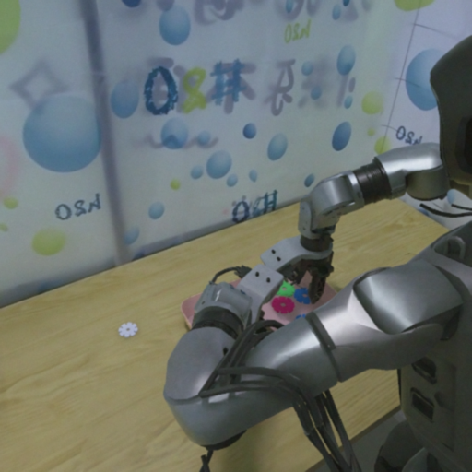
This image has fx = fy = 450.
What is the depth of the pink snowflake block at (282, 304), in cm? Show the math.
Real size ≈ 4.1 cm
Edges: (272, 304), (294, 304)
Size in the image = 294 - 272 = 22 px
Distance = focal length · real size / size in the image = 450 · 4.1 / 22 = 83.9 cm
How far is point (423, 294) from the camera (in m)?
0.386
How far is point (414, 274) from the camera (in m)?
0.401
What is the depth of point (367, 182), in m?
0.630
